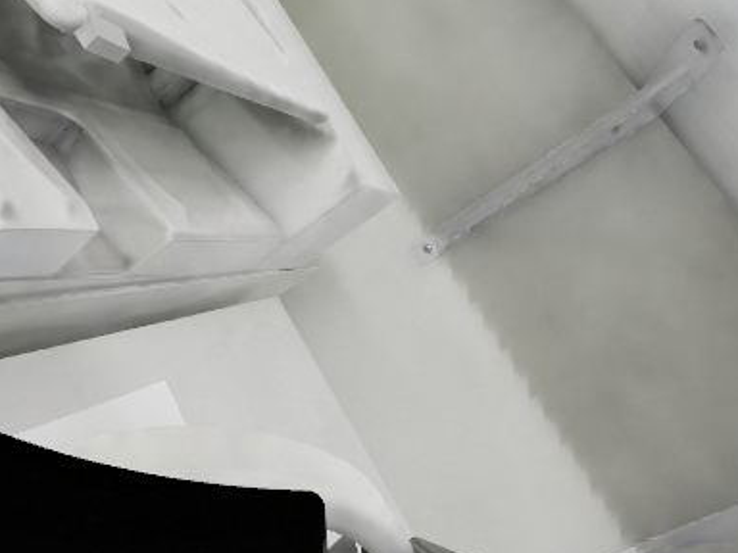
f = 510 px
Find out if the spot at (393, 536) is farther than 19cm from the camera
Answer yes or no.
no
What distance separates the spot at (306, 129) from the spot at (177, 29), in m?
I get 0.161m.
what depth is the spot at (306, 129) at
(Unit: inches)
14.7in from the camera.
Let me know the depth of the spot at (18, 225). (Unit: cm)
I'd estimate 17.7cm.
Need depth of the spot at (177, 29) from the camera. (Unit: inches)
I'd estimate 8.6in.
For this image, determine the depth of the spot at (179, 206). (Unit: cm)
29.0cm from the camera.
